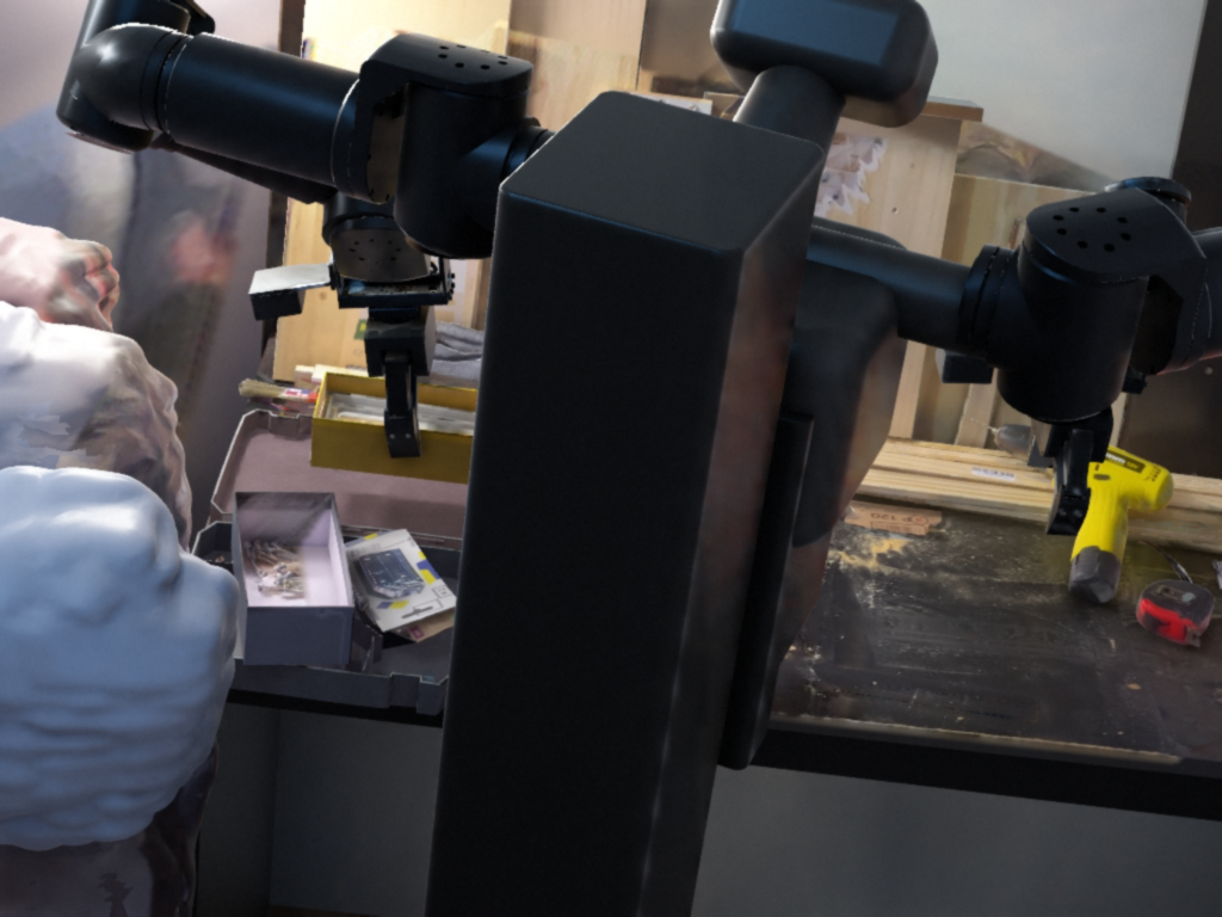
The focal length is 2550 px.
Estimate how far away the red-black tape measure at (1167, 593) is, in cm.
236.5
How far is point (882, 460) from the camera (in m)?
2.49
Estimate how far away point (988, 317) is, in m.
1.71
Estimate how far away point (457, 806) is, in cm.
168.4
